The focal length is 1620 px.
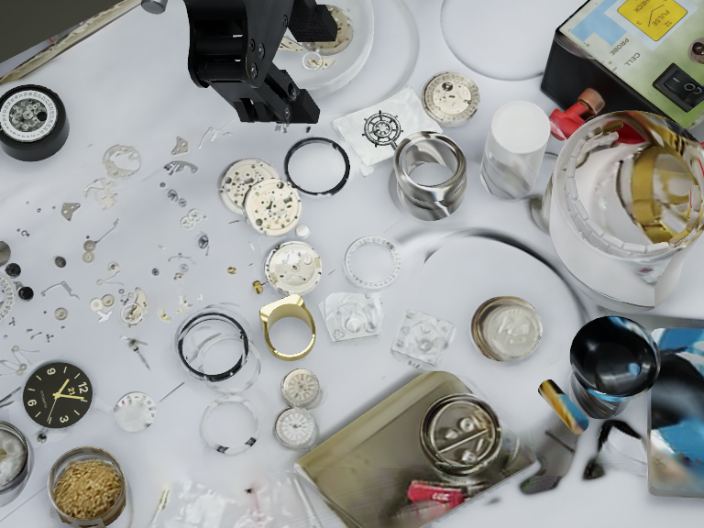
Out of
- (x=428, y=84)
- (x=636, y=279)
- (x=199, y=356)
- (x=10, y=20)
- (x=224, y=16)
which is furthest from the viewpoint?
(x=428, y=84)

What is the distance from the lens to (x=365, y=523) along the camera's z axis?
26.51 inches

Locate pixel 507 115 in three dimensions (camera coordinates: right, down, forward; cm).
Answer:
(6.7, -6.4, 70.1)

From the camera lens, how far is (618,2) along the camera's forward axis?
2.364 feet

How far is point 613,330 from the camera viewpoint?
67.8cm

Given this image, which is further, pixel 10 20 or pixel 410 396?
pixel 410 396

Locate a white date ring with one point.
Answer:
[352,275]

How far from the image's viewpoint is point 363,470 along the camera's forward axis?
0.682m

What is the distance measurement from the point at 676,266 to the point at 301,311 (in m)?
0.161

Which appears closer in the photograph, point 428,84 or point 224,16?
point 224,16

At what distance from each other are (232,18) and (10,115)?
16.4 cm

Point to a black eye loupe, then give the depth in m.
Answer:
(602, 374), 0.677 m

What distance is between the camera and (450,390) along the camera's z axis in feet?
2.285

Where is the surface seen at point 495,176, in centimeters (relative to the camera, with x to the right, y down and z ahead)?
(6.4, -3.9, 72.2)

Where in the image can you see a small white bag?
[385, 130]

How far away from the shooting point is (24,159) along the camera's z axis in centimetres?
73.7

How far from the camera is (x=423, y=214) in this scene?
0.726 meters

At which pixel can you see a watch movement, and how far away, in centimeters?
(35,133), 72.9 centimeters

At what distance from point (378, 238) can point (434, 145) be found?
0.049 m

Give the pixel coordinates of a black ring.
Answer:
[194, 322]

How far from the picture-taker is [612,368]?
0.679 metres

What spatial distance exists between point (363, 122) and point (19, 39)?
22.18 inches

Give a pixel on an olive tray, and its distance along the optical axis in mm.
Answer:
(386, 469), 682 mm
